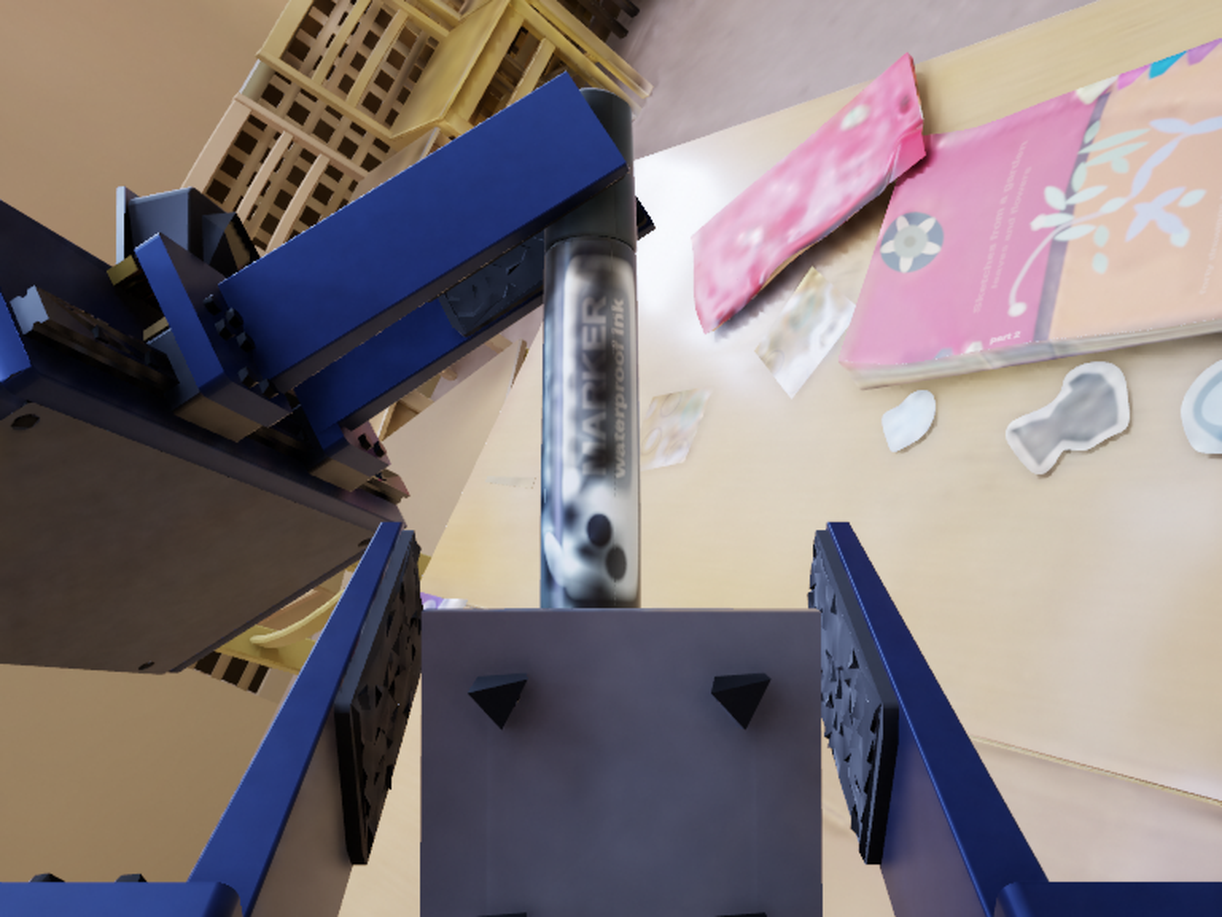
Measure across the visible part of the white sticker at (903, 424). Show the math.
True size ≈ 3.3 cm
Edge pixels: (886, 437), (935, 401)
Apparent size = √((935 - 886)² + (437 - 401)²) = 61 px
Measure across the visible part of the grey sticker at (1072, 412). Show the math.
True size ≈ 6.0 cm
Edge pixels: (1010, 447), (1126, 384)
Apparent size = √((1126 - 1010)² + (447 - 384)²) = 132 px
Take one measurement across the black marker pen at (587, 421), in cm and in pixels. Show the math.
True size ≈ 2.0 cm
Edge pixels: (540, 421), (639, 421)
Apparent size = 639 - 540 = 99 px
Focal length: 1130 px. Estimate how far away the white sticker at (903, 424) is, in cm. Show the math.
Distance = focal length × true size / apparent size = 1130 × 3.3 / 61 = 61.1 cm
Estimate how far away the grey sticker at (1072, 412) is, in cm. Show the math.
Distance = focal length × true size / apparent size = 1130 × 6.0 / 132 = 51.4 cm
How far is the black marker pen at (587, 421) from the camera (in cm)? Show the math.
Distance = focal length × true size / apparent size = 1130 × 2.0 / 99 = 22.8 cm
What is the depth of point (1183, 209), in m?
0.52
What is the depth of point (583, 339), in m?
0.23
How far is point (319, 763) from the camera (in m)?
0.13
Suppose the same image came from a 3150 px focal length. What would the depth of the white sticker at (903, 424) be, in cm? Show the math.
Distance = focal length × true size / apparent size = 3150 × 3.3 / 61 = 170.4 cm
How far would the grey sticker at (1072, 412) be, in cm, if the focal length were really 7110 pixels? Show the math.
Distance = focal length × true size / apparent size = 7110 × 6.0 / 132 = 323.2 cm
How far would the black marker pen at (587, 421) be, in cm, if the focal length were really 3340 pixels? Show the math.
Distance = focal length × true size / apparent size = 3340 × 2.0 / 99 = 67.5 cm
